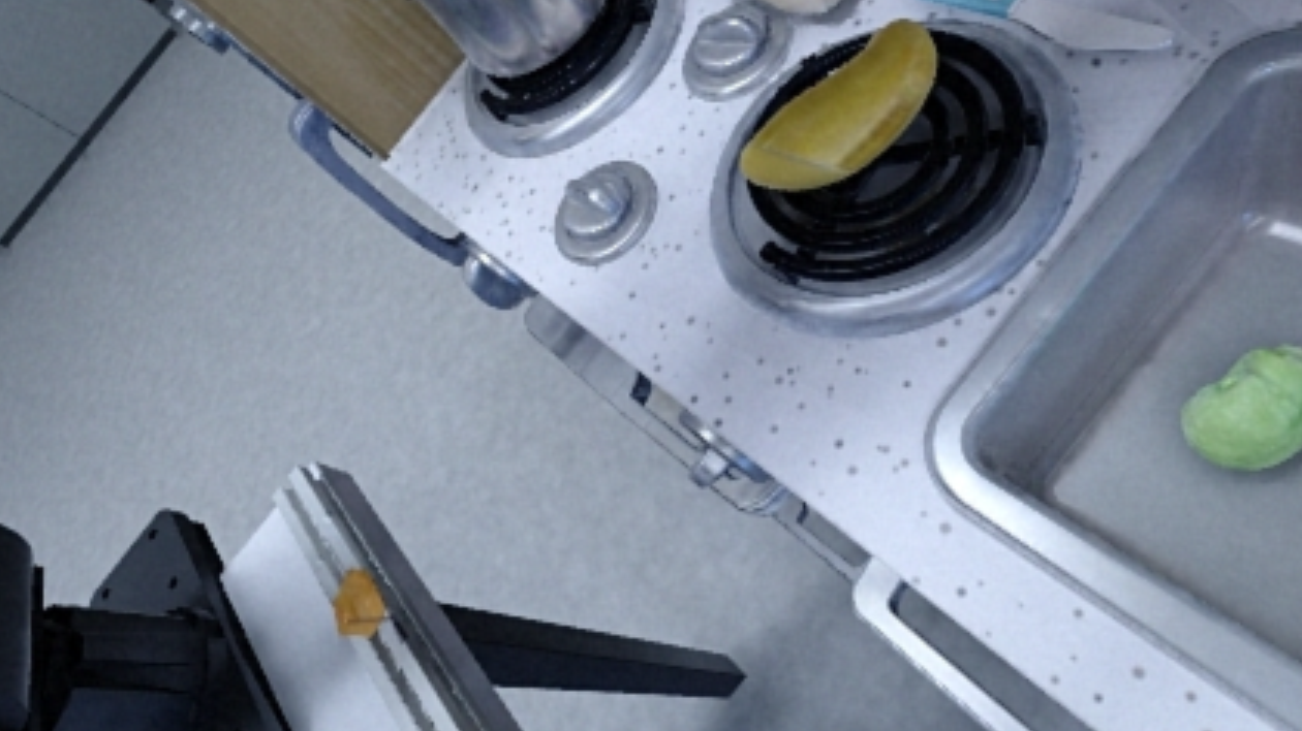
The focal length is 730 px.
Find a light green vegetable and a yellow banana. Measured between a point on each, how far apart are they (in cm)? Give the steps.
Light green vegetable: pixel (1269, 425), depth ≈ 22.6 cm
Yellow banana: pixel (835, 116), depth ≈ 23.6 cm
Difference in the image plane ≈ 16.5 cm
Depth difference = 23.6 - 22.6 = 1.0 cm
Straight-line distance = sqrt(difference in the image plane^2 + depth difference^2) = sqrt(16.5^2 + 1.0^2) = 16.5 cm
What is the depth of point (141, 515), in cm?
150.0
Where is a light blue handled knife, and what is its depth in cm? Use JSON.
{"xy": [1092, 35], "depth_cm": 25.4}
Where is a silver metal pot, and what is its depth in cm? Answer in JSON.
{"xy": [519, 10], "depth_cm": 33.4}
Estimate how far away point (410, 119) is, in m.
0.436
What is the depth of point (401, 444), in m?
1.229
